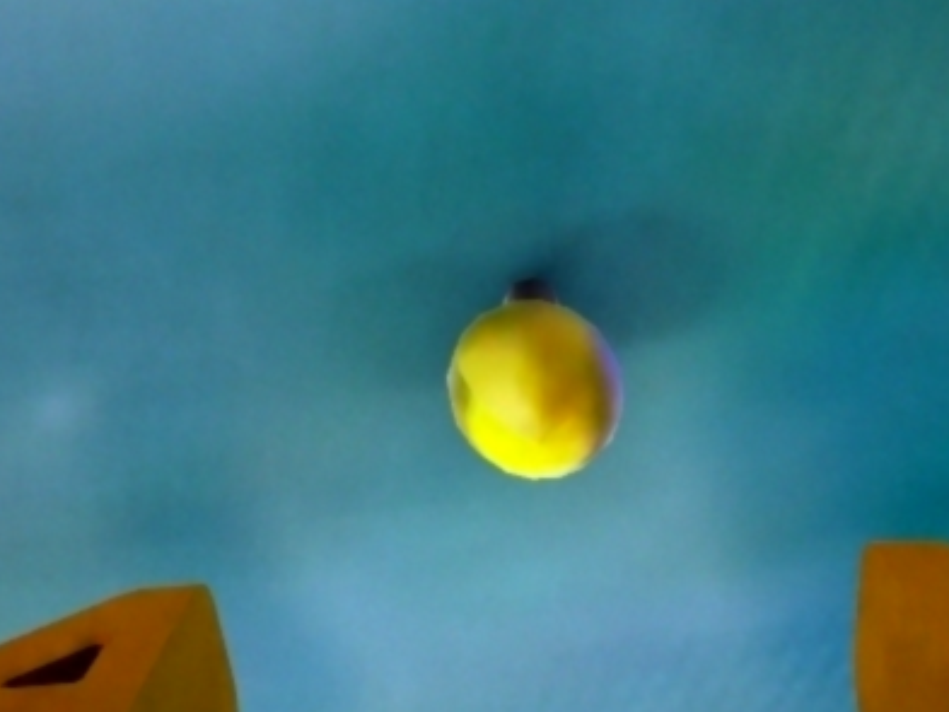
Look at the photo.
How far apart are the jaw tips and the small yellow ball at x=563, y=409? Give it in centimetres.

6

Teleop check — nudging the hand 3 cm forward, would it still be short of the point at x=532, y=399? Write 1 for yes and 0 for no.

1

Let me know the depth of the point at x=481, y=377. Give it in centimetres.

15

am I lined up on the point at x=505, y=327 to within 0.92 cm
Write 1 for yes and 0 for no.

0

How far is the point at x=505, y=327 in front of your fingers, counting only the direction they point? Give it in centimetres.

6

